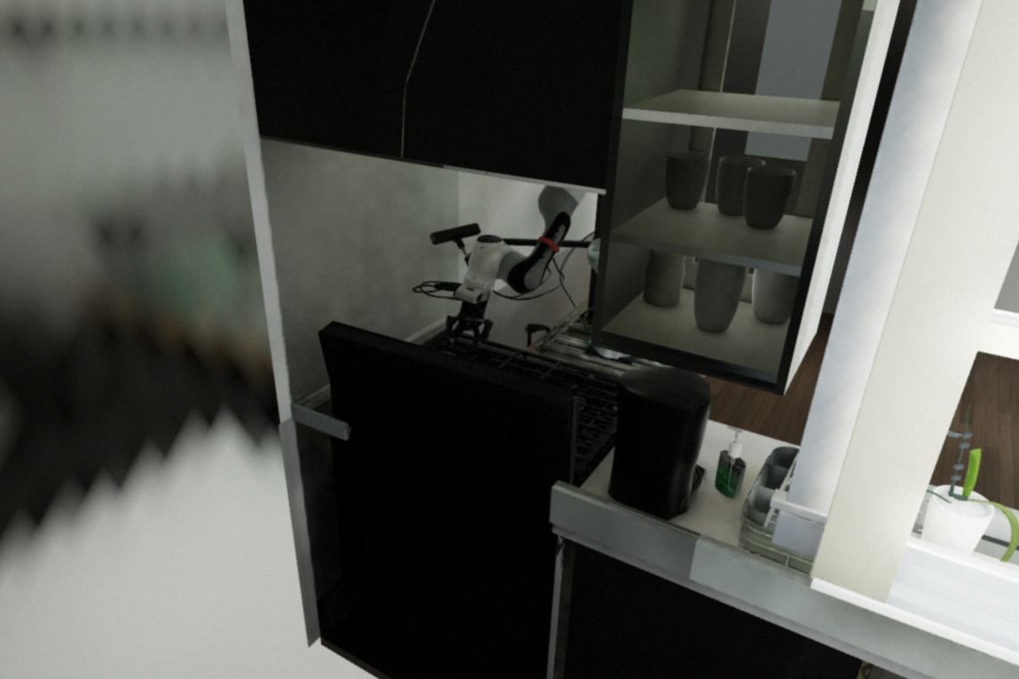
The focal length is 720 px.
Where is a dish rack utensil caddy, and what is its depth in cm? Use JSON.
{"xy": [784, 464], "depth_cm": 173.2}
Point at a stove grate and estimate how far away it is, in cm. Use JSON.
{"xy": [604, 433], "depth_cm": 197.8}
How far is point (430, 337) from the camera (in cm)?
263.8
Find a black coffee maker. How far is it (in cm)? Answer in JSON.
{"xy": [646, 445], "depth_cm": 163.4}
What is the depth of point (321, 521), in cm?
236.0
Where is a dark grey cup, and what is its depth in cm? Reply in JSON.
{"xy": [760, 203], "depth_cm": 133.6}
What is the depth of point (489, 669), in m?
2.183
